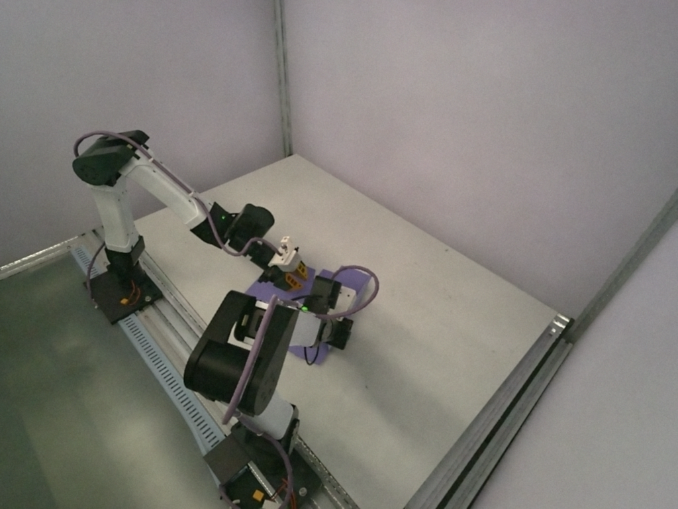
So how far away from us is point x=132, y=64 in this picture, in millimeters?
1032
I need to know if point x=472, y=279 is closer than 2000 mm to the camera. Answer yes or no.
Yes
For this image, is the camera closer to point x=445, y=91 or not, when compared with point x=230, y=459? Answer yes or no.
No
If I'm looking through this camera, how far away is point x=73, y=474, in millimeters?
696
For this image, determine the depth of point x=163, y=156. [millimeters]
1229
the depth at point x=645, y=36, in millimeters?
655
